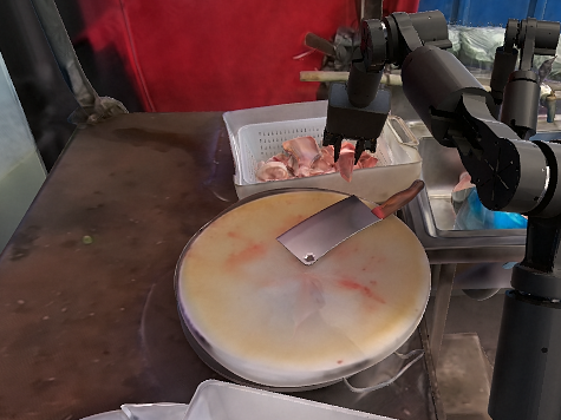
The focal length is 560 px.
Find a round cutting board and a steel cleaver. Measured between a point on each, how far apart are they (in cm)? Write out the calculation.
Round cutting board: pixel (352, 302), depth ≈ 89.1 cm
Steel cleaver: pixel (311, 236), depth ≈ 100.7 cm
Offset across the image ≈ 12.6 cm
Depth offset = 100.7 - 89.1 = 11.6 cm
Straight-line distance = √(offset across the image² + depth offset²) = √(12.6² + 11.6²) = 17.1 cm
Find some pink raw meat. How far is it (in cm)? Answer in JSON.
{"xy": [304, 152], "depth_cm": 129.1}
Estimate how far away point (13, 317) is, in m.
0.989
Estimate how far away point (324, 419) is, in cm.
76.1
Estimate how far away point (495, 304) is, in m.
2.154
